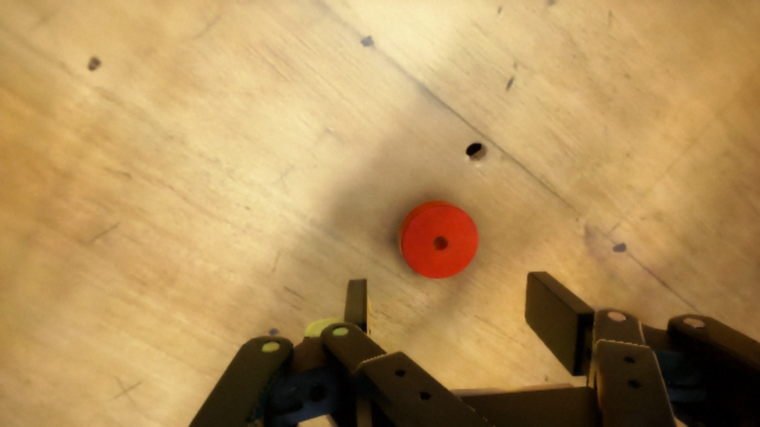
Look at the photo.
How far must the fingertips go to be at the red disc in inches? Roughly 1.2 inches.
Does the end effector need a leftward or rightward shift to align with point (397, 5)? Left.
Figure out whether point (734, 171) lies left or right of the hand. Right.
How far is point (429, 87) laterally from where the fingertips are in inches? Left: 0.1 inches.
